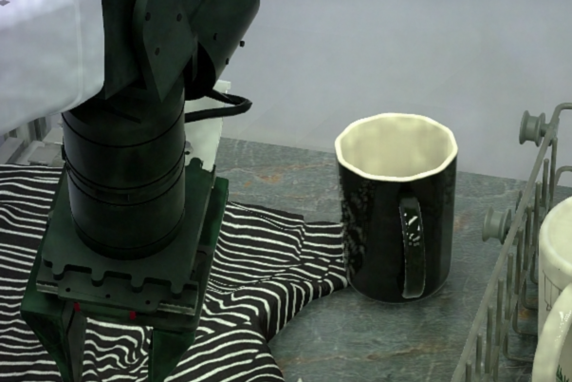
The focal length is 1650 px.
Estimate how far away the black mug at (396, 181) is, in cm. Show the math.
True size: about 13.6 cm
Edges: (396, 113), (396, 303)
Apparent size = 303 - 113 = 190 px
Distance from the camera = focal length * true size / apparent size = 1650 * 13.6 / 190 = 118.1 cm
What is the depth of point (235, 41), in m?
0.804
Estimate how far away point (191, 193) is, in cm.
84.9
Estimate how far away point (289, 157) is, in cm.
134.9
